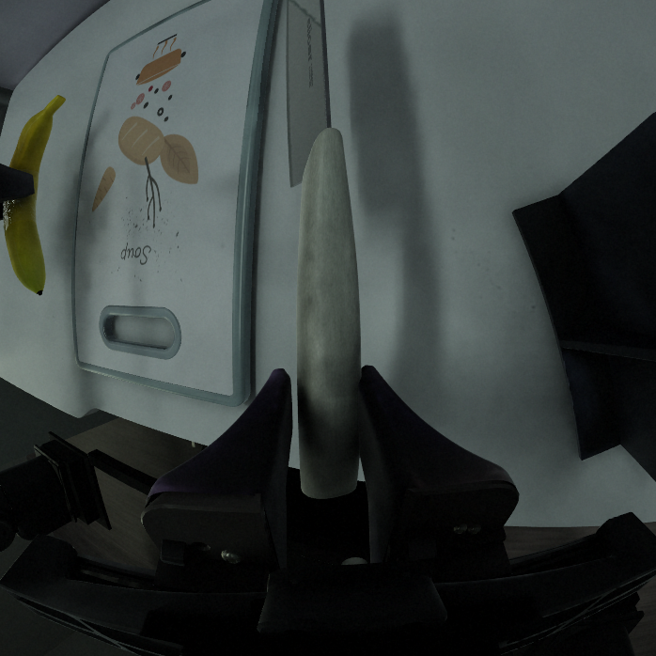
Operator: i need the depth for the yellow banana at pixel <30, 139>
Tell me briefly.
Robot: 0.208 m, roughly.
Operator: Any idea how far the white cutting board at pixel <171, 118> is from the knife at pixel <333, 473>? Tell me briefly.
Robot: It's about 0.279 m.
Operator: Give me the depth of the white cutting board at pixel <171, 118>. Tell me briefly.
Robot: Depth: 0.226 m.
